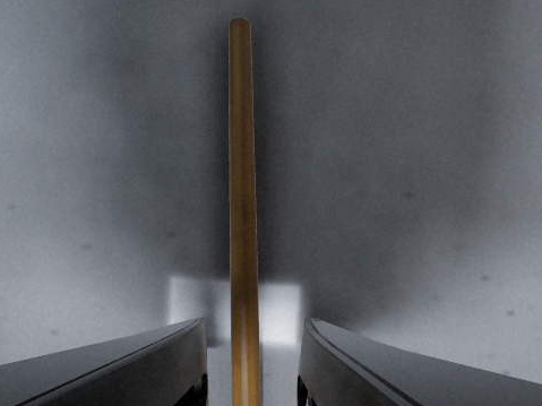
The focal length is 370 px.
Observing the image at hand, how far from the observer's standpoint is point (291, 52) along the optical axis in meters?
0.075

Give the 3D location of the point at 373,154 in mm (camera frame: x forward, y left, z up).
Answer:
(78, -22, 10)

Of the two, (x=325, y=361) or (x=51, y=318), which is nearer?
(x=325, y=361)

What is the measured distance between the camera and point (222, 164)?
0.078 m

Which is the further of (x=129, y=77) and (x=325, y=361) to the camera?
(x=129, y=77)

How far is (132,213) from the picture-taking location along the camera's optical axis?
3.14 inches

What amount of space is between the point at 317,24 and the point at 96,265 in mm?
69

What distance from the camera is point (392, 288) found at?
8.3 centimetres

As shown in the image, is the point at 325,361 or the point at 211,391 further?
the point at 211,391

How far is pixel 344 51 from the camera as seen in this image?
0.246ft

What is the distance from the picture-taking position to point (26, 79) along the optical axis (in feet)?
0.246

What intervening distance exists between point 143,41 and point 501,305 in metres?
0.096

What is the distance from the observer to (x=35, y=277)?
8.2 centimetres

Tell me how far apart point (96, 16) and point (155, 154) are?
2.9cm

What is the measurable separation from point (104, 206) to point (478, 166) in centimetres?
8.0

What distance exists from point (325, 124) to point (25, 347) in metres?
0.085

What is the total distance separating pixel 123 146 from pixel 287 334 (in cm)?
5.5

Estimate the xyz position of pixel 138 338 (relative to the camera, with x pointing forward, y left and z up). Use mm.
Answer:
(49, 18, -18)

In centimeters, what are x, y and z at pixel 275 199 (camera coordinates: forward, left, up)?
(8.0, -0.1, 0.1)

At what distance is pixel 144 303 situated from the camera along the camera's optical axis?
0.273ft

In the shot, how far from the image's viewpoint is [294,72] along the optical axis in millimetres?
75
